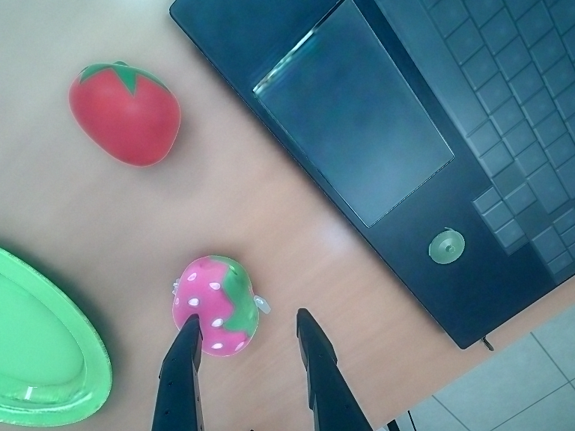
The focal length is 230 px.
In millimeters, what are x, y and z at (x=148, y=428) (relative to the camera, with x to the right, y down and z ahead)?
(-143, 220, 234)

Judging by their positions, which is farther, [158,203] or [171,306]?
[171,306]

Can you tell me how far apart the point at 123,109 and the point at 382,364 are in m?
0.291

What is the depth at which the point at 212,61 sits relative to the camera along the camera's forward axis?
13.6cm

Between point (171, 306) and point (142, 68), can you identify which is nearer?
point (142, 68)

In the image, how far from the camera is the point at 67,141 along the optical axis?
0.526ft

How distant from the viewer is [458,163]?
6.27 inches

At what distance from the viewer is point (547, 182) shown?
165 mm

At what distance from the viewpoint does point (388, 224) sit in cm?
16.9

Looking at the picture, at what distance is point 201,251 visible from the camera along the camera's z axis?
0.187 m

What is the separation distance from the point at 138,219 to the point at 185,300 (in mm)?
75

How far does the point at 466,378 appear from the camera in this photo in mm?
1224

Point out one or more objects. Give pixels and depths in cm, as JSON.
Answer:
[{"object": "pink strawberry", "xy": [225, 318], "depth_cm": 15.6}, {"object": "suction cup", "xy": [451, 246], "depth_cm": 17.1}, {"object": "red strawberry", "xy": [139, 113], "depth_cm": 11.6}]

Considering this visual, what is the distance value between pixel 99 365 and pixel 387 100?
0.307m

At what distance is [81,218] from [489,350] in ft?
1.279

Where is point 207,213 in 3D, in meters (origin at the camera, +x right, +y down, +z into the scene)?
(-0.063, -0.001, 0.179)

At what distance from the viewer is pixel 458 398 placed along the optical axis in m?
1.259

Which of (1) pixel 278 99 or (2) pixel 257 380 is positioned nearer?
(1) pixel 278 99
